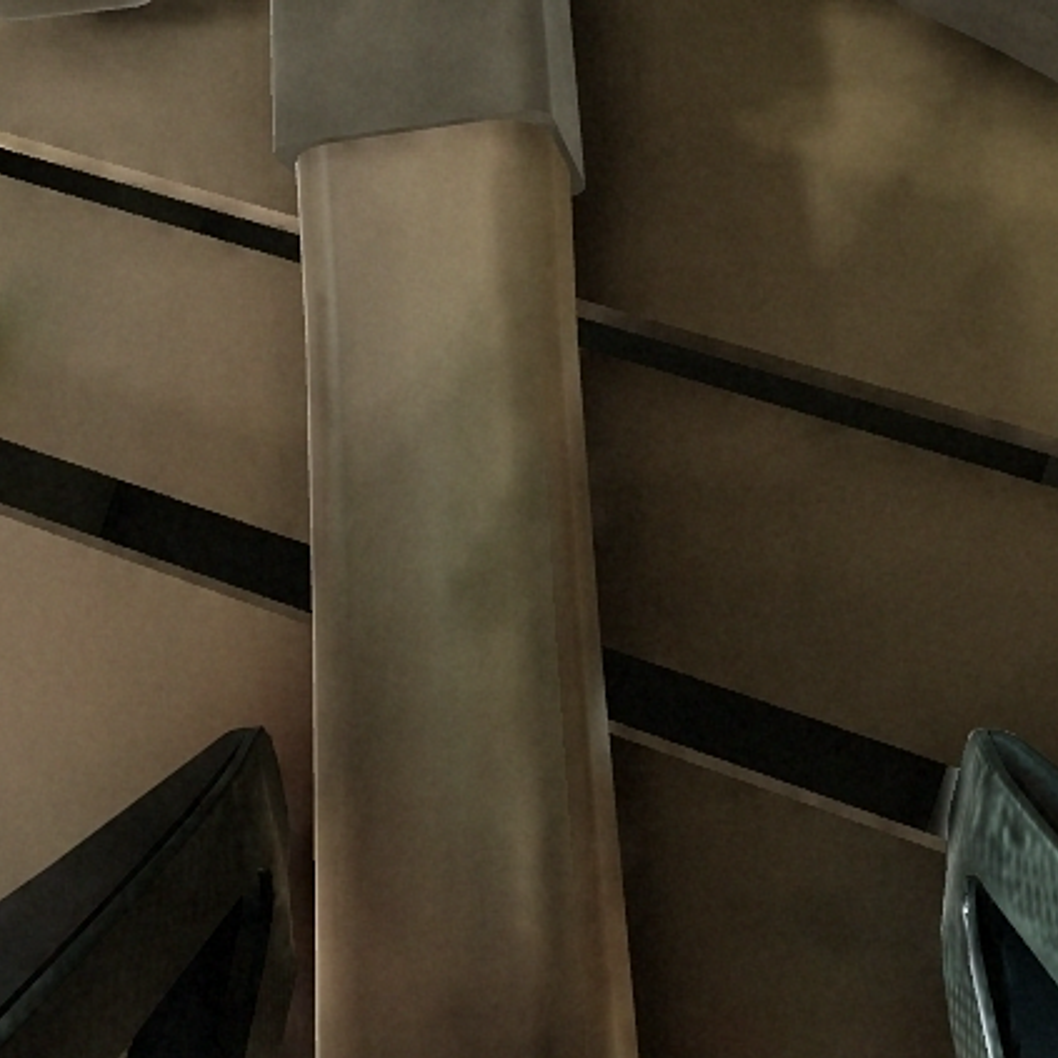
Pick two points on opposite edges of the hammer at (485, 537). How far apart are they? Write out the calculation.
Real size ≈ 3.0 cm
Opposite edges: (310, 546), (592, 533)
Apparent size = √((592 - 310)² + (546 - 533)²) = 282 px
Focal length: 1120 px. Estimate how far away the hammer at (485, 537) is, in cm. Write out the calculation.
Distance = focal length × real size / apparent size = 1120 × 3.0 / 282 = 11.9 cm
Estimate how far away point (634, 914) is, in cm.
13.5
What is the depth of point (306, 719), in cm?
14.3
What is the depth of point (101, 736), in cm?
14.8
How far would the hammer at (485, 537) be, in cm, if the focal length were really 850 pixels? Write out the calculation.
Distance = focal length × real size / apparent size = 850 × 3.0 / 282 = 9.0 cm
